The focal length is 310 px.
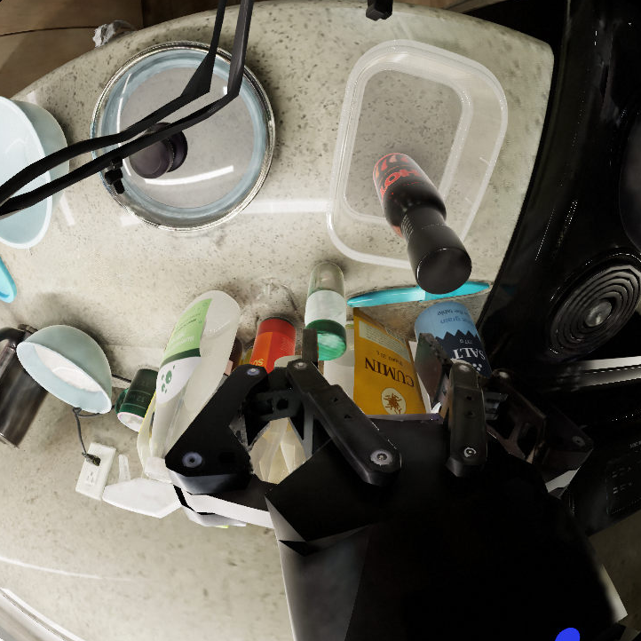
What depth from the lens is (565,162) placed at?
0.636ft

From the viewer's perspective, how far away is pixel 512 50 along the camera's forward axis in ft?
0.544

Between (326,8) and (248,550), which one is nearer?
(326,8)

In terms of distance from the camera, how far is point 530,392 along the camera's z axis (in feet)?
0.342

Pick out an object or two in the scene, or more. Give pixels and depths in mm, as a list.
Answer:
- spice jar [330, 276]: 328 mm

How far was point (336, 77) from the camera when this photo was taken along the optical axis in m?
0.210

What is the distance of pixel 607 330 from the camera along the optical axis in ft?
1.106

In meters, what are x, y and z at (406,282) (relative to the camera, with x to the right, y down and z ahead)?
(0.106, -0.047, 0.370)

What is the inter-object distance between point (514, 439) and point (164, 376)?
0.331m

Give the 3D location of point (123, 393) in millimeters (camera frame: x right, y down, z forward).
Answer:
(-407, 152, 540)

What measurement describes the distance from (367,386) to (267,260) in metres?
0.183

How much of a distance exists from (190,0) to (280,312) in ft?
3.763

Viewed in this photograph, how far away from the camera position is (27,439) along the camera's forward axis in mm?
468

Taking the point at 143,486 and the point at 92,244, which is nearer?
the point at 143,486

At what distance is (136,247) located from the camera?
33.8 centimetres

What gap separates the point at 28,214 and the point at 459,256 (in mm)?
460

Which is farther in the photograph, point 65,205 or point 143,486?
point 65,205

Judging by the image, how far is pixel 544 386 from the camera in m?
0.425
